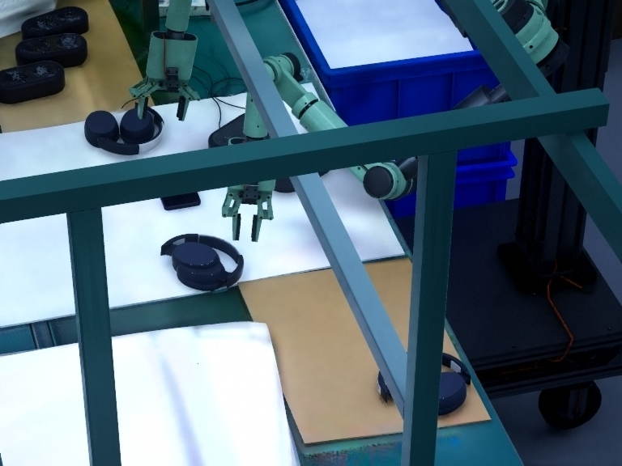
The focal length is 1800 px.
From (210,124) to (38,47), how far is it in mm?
489

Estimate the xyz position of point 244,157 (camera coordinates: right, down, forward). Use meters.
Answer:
(-0.081, -0.092, 2.194)

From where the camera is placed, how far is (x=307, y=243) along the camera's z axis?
3702mm

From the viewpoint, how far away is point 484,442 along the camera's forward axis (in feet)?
10.693

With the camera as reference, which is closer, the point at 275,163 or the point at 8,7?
the point at 275,163

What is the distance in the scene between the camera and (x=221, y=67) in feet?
13.905

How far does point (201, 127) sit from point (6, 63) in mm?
538

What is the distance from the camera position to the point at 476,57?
432.4 cm

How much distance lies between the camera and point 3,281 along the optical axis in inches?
141.66

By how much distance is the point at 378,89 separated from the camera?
4.327 m

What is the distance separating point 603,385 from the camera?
444.1 cm

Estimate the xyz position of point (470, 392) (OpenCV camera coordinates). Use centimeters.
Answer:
(29.7, 29.9, 335.7)

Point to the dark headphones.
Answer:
(206, 277)

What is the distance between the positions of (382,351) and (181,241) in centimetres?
107.0

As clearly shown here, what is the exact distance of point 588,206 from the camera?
227.0 cm

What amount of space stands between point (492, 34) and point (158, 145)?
1.584 metres

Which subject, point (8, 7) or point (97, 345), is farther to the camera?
point (8, 7)

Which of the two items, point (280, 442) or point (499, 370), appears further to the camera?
point (499, 370)
